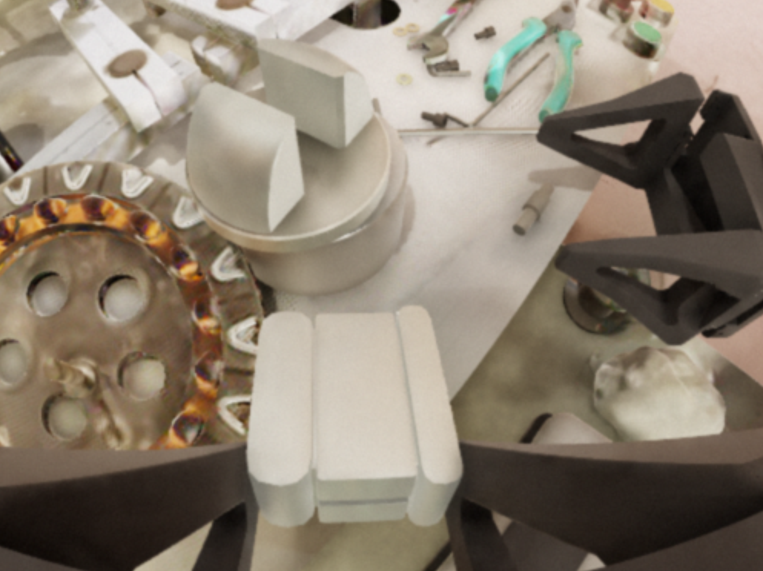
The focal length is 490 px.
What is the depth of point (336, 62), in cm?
16.3
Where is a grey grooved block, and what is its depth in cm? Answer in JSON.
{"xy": [370, 375], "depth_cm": 9.2}
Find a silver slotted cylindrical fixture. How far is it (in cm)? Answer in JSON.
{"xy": [292, 169], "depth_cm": 16.0}
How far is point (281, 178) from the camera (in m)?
0.157
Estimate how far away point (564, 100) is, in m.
0.263
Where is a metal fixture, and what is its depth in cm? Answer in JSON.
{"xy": [238, 8], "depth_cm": 24.9}
